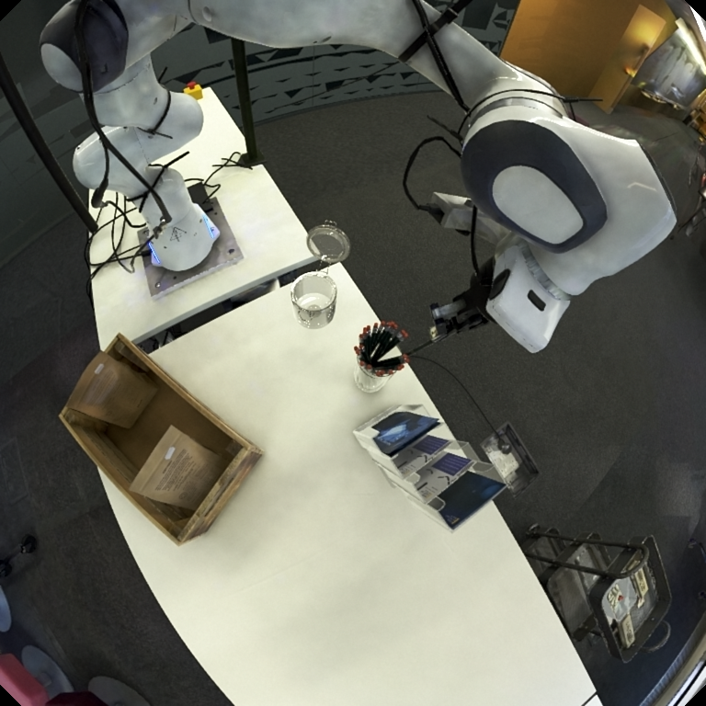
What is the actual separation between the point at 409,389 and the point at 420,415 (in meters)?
0.140

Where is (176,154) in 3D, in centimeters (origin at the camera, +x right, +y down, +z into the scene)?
(-61.0, -68.7, 90.4)

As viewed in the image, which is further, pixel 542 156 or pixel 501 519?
pixel 501 519

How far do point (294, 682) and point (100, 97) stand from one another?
3.453ft

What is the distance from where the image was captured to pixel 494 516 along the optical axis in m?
0.621

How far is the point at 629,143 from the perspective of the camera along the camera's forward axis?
14.5 cm

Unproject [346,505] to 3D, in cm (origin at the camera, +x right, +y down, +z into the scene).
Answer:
(-1.4, 29.9, 60.9)

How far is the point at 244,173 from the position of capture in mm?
883

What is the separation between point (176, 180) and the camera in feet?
1.729

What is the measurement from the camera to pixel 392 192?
1922 mm

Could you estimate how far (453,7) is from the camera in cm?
15.5

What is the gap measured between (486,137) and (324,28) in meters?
0.136

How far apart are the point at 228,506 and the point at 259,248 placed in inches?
23.55

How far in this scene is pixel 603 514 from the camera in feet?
4.314

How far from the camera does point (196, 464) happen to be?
501 millimetres

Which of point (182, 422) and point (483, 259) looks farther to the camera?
point (483, 259)

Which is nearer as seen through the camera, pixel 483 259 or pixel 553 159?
pixel 553 159
